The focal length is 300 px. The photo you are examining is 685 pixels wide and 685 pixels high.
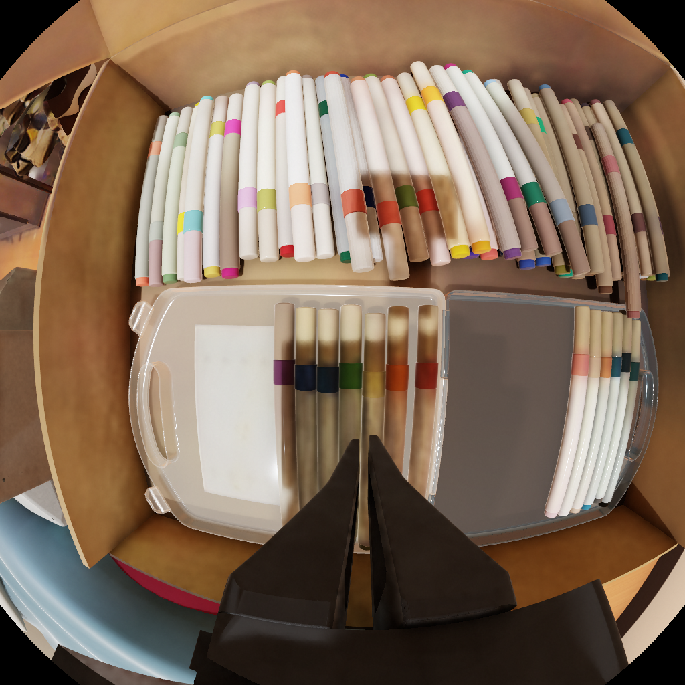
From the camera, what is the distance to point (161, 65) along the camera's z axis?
0.333 ft

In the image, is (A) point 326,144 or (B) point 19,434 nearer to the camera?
(A) point 326,144

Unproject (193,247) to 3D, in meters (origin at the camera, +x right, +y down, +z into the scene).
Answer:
(-0.075, -0.048, 0.132)

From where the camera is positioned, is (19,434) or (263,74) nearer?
(263,74)

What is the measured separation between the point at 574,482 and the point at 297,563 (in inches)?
6.81

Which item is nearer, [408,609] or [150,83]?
[408,609]

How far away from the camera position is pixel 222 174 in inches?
5.36

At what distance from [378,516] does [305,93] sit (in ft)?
0.664

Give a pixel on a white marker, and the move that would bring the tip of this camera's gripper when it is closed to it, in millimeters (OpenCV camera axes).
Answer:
(296, 132), offset (-32, -149, 15)

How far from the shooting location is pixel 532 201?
0.376 feet

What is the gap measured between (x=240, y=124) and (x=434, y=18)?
0.129 metres

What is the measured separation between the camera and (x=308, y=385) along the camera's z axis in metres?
0.133

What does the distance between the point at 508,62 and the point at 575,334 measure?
171 millimetres

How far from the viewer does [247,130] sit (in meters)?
0.134

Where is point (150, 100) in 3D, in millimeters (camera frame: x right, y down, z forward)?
(-135, -170, 128)

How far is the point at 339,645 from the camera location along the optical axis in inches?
1.08

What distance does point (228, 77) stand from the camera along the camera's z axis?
0.130 m

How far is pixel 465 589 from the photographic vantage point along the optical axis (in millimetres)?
32
